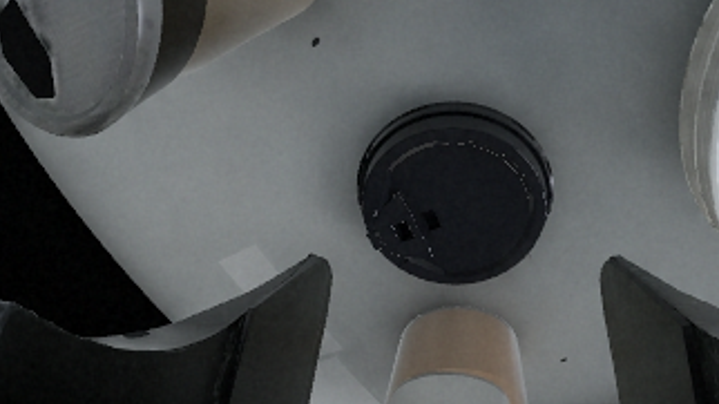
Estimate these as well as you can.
TCP to the black lid at (445, 202) along tool axis - 5.4 centimeters
nearest to tool tip (point (400, 101) vs point (177, 195)) - Point (400, 101)
point (432, 25) depth value - 18.6 centimeters
side offset from the jaws to the black lid at (445, 202) - 0.6 centimeters to the left
point (432, 25) left or right of hand - Left
